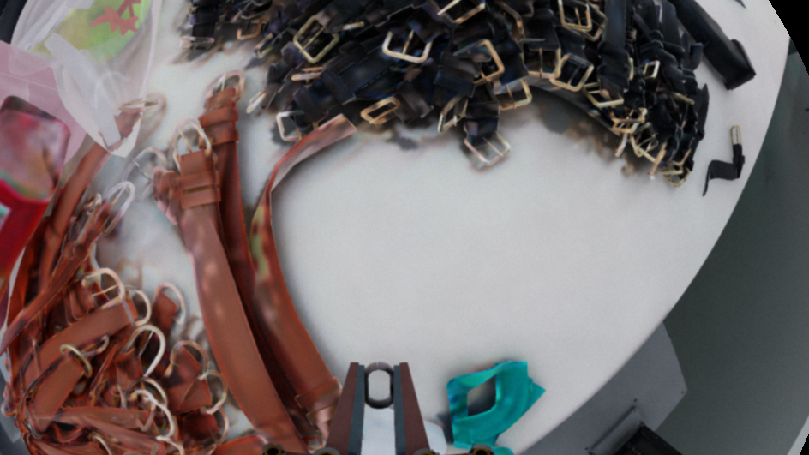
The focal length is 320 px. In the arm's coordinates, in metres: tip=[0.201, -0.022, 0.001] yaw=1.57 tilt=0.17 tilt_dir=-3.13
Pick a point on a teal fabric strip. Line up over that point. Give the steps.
Teal fabric strip: pixel (464, 428)
Where the gripper would land: (380, 345)
Offset right in the image ≈ 0.059 m
Offset up in the image ≈ -0.061 m
Image right, in the arm's axes = (cos(yaw), sin(yaw)) = (cos(1.57), sin(1.57)) = (0.001, 1.000)
Image up, in the arm's axes = (-sin(yaw), cos(yaw)) = (-1.000, 0.001)
Move = offset right · image right + offset up · image up = 0.059 · (0.001, 1.000) + (-0.061) · (-1.000, 0.001) = (0.061, 0.059) m
New position = tip + move = (0.201, -0.022) + (0.061, 0.059) = (0.262, 0.037) m
Length of the move = √(0.061² + 0.059²) = 0.085 m
Lined up before moving (within 0.02 m)? 0.085 ≥ 0.02, so no
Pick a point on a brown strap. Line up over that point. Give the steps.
Brown strap: pixel (262, 404)
Where the gripper would land: (380, 345)
Offset right in the image ≈ -0.073 m
Offset up in the image ≈ -0.028 m
Image right, in the arm's axes = (cos(yaw), sin(yaw)) = (cos(1.57), sin(1.57)) = (0.001, 1.000)
Image up, in the arm's axes = (-sin(yaw), cos(yaw)) = (-1.000, 0.001)
Move = offset right · image right + offset up · image up = -0.073 · (0.001, 1.000) + (-0.028) · (-1.000, 0.001) = (0.028, -0.073) m
New position = tip + move = (0.201, -0.022) + (0.028, -0.073) = (0.229, -0.095) m
Length of the move = √(0.028² + (-0.073)²) = 0.078 m
Lined up before moving (within 0.02 m)? 0.078 ≥ 0.02, so no
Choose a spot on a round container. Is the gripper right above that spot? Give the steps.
Round container: pixel (113, 50)
Where the gripper would land: (380, 345)
Offset right in the image ≈ -0.172 m
Offset up in the image ≈ 0.201 m
Image right, in the arm's axes = (cos(yaw), sin(yaw)) = (cos(1.57), sin(1.57)) = (0.001, 1.000)
Image up, in the arm's axes = (-sin(yaw), cos(yaw)) = (-1.000, 0.001)
Move = offset right · image right + offset up · image up = -0.172 · (0.001, 1.000) + 0.201 · (-1.000, 0.001) = (-0.201, -0.172) m
New position = tip + move = (0.201, -0.022) + (-0.201, -0.172) = (0.000, -0.194) m
Length of the move = √((-0.201)² + (-0.172)²) = 0.265 m
Lined up (within 0.02 m)? 0.265 ≥ 0.02, so no
